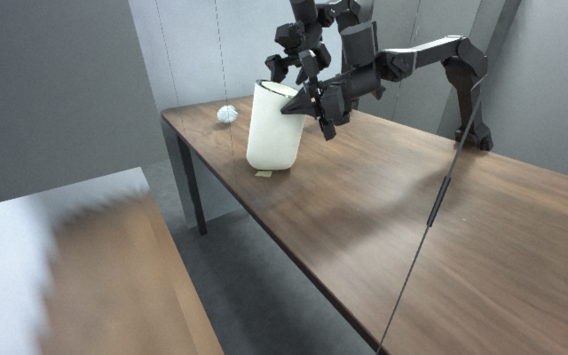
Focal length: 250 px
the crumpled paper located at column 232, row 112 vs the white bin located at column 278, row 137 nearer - The white bin
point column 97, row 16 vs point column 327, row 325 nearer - Point column 327, row 325
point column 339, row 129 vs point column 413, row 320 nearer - Point column 413, row 320
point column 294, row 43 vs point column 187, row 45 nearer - Point column 294, row 43
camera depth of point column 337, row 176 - 64.1 cm
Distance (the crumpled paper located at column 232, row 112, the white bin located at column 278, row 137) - 39.6 cm
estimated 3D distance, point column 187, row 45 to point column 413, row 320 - 123.4 cm
